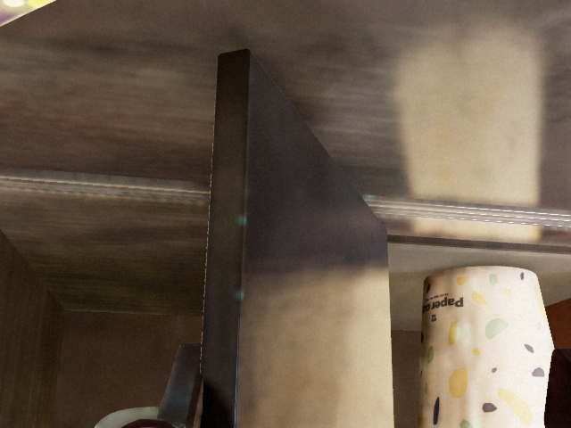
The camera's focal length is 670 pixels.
You point straight at the point at (x=558, y=24) after moving 0.044 meters right and 0.083 meters up.
Only counting the approach direction, the point at (x=558, y=24) is forward of the fingertip plane by 0.009 meters.
Compared with the jaws, the point at (x=566, y=249) is off to the right.
For the fingers to line up with the point at (x=193, y=262), the hand should shift 0.067 meters left.
Projected onto the approach axis, the distance from the fingertips to the point at (x=566, y=249) comes to 0.146 meters.
The fingertips would draw level with the point at (x=193, y=262) after a forward move of 0.187 meters.
